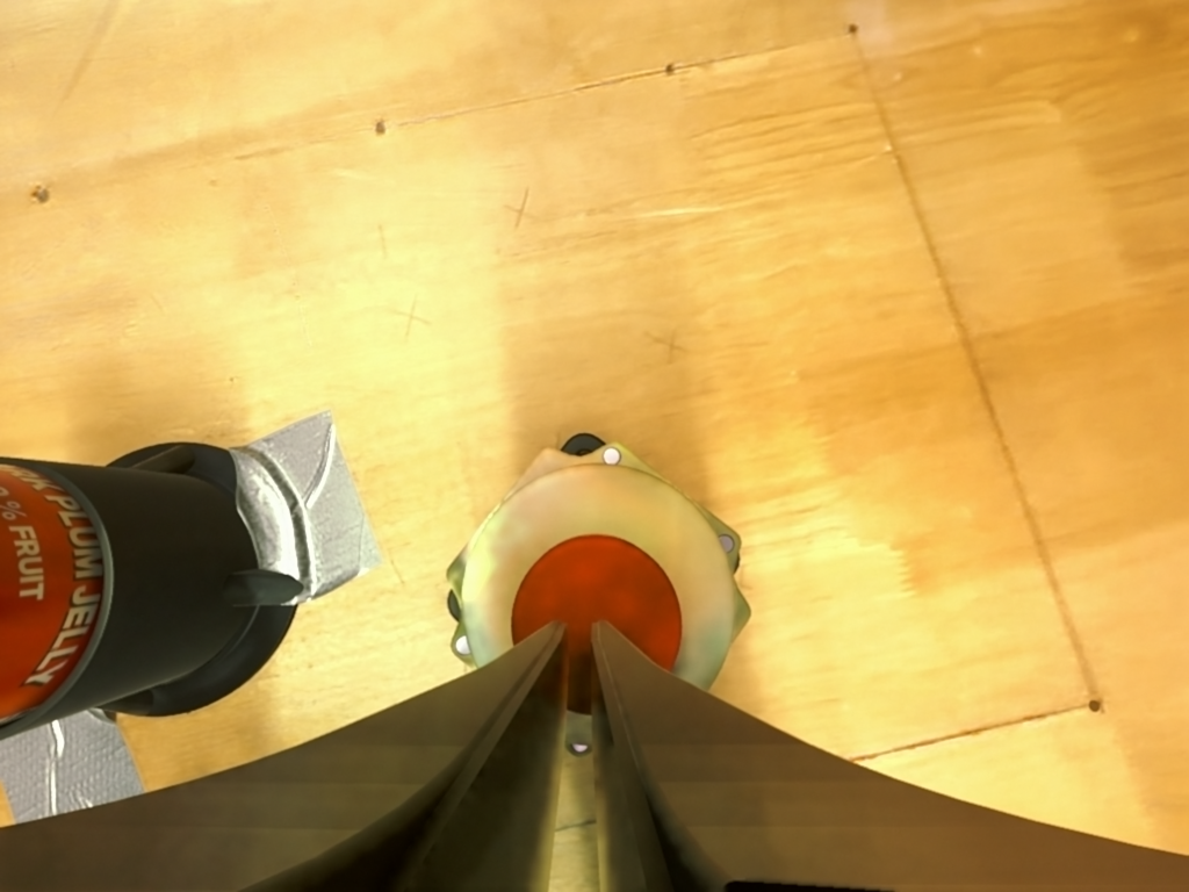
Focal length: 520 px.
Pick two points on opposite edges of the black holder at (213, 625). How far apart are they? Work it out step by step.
Real size ≈ 10.4 cm
Opposite edges: (133, 450), (156, 716)
Apparent size = √((156 − 133)² + (716 − 450)²) = 267 px
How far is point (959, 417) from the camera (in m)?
0.217
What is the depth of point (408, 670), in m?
0.205
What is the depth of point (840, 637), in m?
0.206
